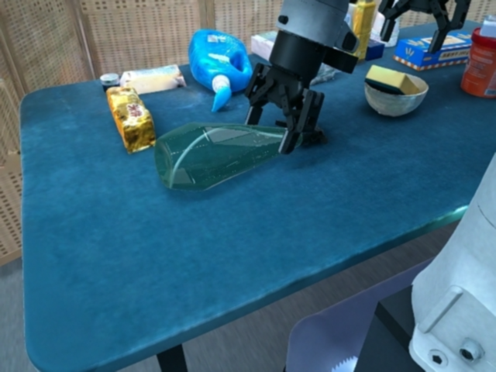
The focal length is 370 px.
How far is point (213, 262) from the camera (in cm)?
44.7
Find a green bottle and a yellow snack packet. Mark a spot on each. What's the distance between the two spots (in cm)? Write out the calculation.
Green bottle: pixel (215, 153), depth ~ 49.9 cm
Yellow snack packet: pixel (134, 130), depth ~ 62.5 cm
Offset in the image plane ~ 15.6 cm
Depth offset = 62.5 - 49.9 = 12.6 cm
Total distance = sqrt(offset in the image plane**2 + depth offset**2) = sqrt(15.6**2 + 12.6**2) = 20.1 cm
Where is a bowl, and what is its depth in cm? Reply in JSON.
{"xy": [387, 104], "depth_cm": 69.5}
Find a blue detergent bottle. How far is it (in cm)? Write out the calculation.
Pixel: (226, 51)
Edge pixels: (189, 58), (250, 63)
Apparent size = sqrt((250 - 189)**2 + (63 - 58)**2) = 61 px
Real size ~ 14.2 cm
Depth = focal length * real size / apparent size = 370 * 14.2 / 61 = 86.1 cm
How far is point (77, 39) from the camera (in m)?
1.405
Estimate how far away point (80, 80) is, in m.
1.438
